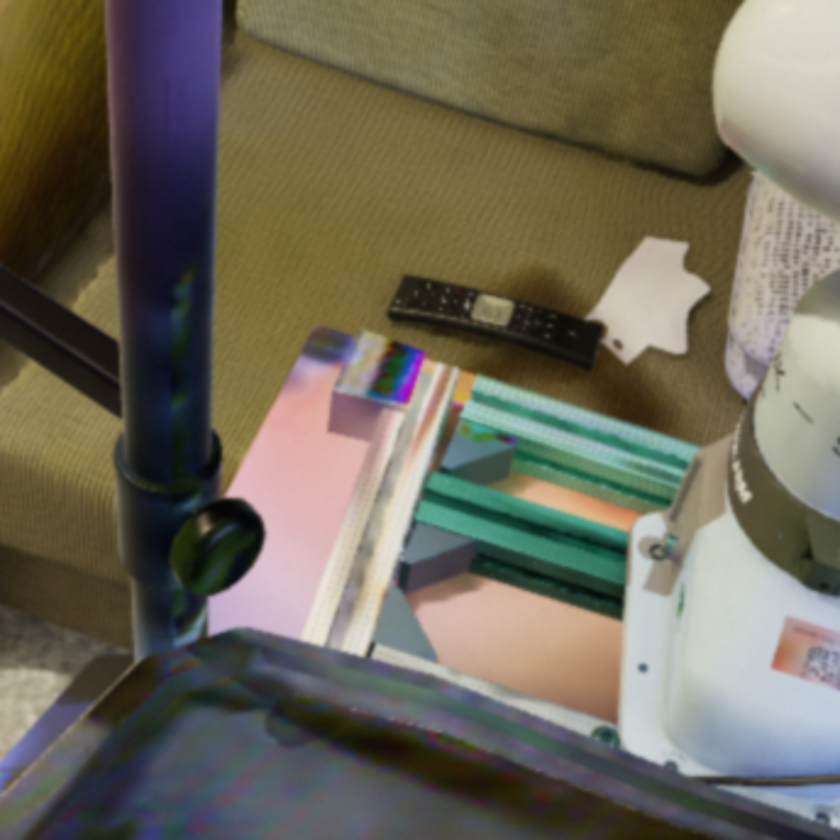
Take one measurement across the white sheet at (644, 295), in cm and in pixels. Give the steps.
Physical size ≈ 8.7 cm
Endpoints: (615, 274), (685, 324)
Size in the image = √((685 - 615)² + (324 - 274)²) = 86 px
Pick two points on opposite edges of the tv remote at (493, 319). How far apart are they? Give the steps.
Physical size ≈ 19.3 cm
Endpoints: (395, 294), (598, 346)
Size in the image = √((598 - 395)² + (346 - 294)²) = 210 px
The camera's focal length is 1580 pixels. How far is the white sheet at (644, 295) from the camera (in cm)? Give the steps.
Distance = focal length · physical size / size in the image = 1580 · 8.7 / 86 = 159.8 cm
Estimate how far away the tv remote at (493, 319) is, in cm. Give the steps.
Distance = focal length · physical size / size in the image = 1580 · 19.3 / 210 = 145.2 cm
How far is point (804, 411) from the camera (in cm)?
74.9
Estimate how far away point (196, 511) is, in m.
0.63
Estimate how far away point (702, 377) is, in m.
1.47
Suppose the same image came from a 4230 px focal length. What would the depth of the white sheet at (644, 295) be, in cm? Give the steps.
Distance = focal length · physical size / size in the image = 4230 · 8.7 / 86 = 427.9 cm
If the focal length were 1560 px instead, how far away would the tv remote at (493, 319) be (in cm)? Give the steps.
Distance = focal length · physical size / size in the image = 1560 · 19.3 / 210 = 143.4 cm
